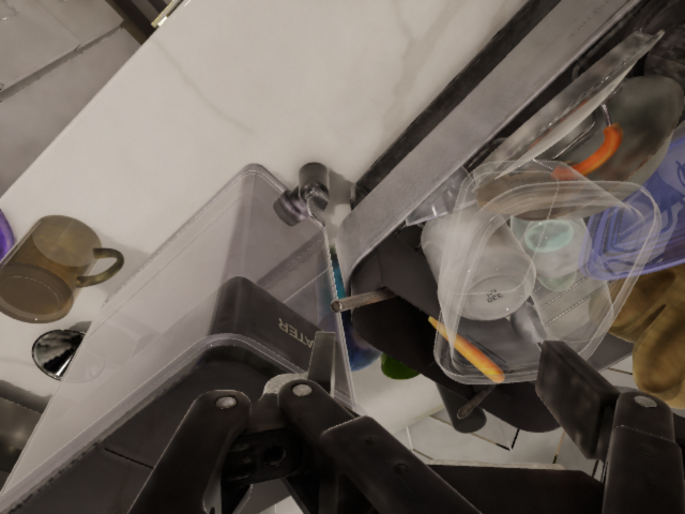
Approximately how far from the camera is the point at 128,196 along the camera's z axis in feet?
1.426

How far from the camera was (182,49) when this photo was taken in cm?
36.0

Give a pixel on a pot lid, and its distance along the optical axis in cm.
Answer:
(537,127), 26.1 cm

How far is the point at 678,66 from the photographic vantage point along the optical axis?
11.67 inches

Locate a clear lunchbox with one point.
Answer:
(585,293)

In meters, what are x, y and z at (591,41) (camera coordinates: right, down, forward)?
(0.151, -0.130, 0.262)

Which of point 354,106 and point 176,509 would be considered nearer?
point 176,509

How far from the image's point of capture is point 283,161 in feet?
1.403

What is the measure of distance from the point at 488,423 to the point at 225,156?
20.91 inches

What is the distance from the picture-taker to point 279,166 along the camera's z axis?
43.1 cm

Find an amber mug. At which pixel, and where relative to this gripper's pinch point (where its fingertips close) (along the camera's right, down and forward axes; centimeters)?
(45, 248), offset (-30.6, -4.2, 23.0)

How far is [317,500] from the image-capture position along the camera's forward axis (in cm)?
10.6

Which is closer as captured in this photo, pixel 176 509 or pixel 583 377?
pixel 176 509

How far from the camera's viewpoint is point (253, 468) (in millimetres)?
106

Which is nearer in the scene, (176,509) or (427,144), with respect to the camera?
(176,509)

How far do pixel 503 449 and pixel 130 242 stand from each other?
0.559 metres

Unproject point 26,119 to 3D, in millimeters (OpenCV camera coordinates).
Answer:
(-451, -196, 617)

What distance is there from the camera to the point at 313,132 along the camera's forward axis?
0.413 meters

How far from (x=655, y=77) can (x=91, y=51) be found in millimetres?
948

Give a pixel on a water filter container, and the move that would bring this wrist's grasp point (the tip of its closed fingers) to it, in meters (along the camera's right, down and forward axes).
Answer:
(272,300), offset (-0.080, -0.007, 0.119)

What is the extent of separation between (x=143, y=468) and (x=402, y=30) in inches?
14.90

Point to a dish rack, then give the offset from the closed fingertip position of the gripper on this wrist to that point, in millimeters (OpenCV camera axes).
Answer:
[361,256], offset (-19, -36, 179)
